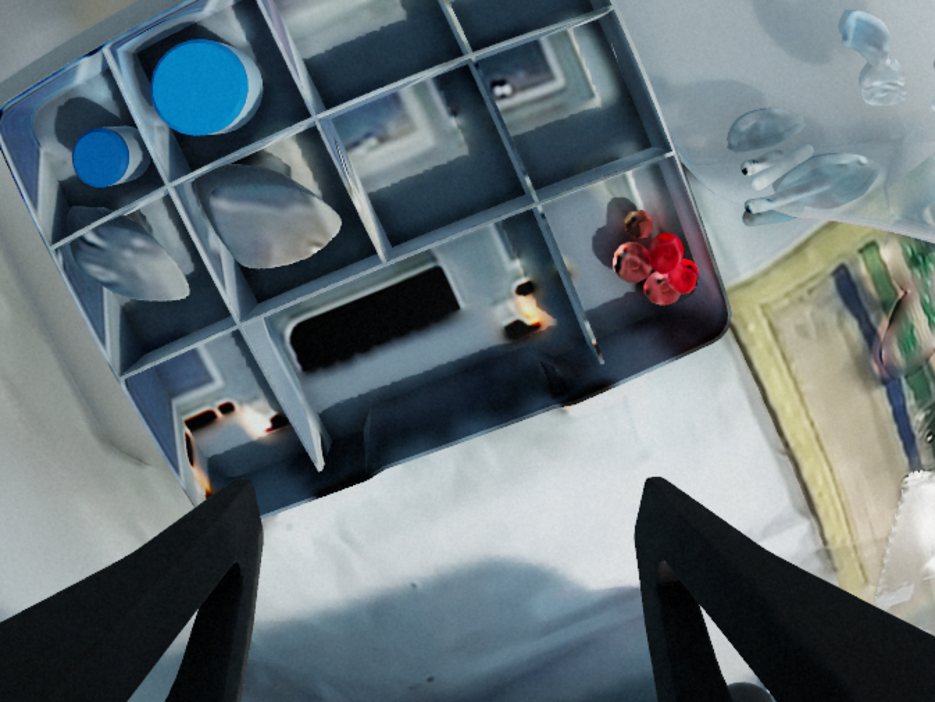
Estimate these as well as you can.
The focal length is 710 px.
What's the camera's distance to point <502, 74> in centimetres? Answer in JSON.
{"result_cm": 31.8}

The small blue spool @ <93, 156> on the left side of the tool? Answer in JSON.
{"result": true}

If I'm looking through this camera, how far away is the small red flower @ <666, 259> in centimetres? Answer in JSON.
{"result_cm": 32.4}

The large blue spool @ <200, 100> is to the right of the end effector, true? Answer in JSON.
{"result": false}

